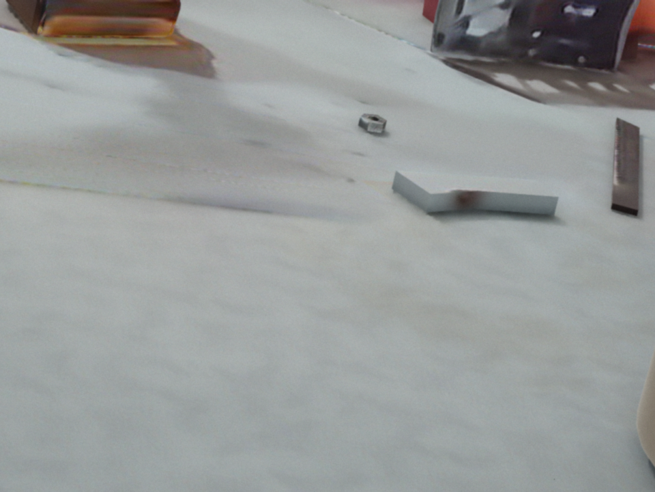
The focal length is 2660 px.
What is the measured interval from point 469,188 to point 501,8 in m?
0.309

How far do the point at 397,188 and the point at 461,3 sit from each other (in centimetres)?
29.8

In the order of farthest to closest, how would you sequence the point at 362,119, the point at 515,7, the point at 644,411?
the point at 515,7
the point at 362,119
the point at 644,411

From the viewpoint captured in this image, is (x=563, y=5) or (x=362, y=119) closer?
(x=362, y=119)

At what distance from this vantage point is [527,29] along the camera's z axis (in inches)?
75.06

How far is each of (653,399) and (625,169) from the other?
1.391 feet

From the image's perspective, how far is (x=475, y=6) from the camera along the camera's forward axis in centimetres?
188.6

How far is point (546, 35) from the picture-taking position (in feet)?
6.275

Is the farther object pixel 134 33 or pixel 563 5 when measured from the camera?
pixel 563 5

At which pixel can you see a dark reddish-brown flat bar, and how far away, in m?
(627, 160), 1.749 m

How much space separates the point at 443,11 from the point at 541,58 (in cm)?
8.8

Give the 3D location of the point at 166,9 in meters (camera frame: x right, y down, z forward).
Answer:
(-0.108, -0.158, 1.784)

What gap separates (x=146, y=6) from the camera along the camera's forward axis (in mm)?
1775

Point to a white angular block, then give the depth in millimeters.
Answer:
(502, 199), 1626 millimeters

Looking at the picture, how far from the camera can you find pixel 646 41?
1.990 m

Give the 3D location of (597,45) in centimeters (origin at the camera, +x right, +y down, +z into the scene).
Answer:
(19.5, -14.5, 192.7)

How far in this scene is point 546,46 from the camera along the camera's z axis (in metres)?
1.915

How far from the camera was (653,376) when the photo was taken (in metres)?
1.332

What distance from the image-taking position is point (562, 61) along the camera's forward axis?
1922 mm
